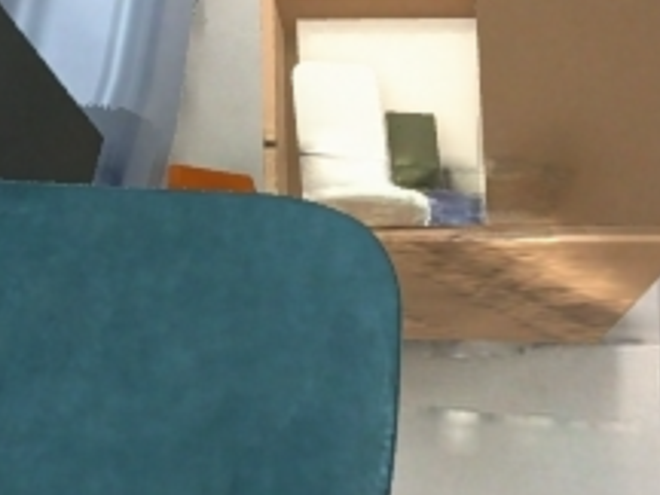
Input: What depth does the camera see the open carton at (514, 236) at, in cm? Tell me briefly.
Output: Estimated at 80.6 centimeters.
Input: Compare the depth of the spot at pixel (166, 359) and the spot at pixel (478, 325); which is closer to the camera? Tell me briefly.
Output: The spot at pixel (166, 359), I think.
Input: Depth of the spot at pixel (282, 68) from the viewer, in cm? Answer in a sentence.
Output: It's roughly 94.0 centimeters from the lens.
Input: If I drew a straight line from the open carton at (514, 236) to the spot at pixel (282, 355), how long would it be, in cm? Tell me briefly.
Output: About 37.5 centimeters apart.
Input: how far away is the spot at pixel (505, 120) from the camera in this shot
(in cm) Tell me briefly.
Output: About 83.8 centimeters from the camera.
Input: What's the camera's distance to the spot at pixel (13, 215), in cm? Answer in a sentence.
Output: It's roughly 52.4 centimeters from the lens.
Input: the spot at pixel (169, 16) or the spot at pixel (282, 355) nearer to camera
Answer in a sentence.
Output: The closer one is the spot at pixel (282, 355).
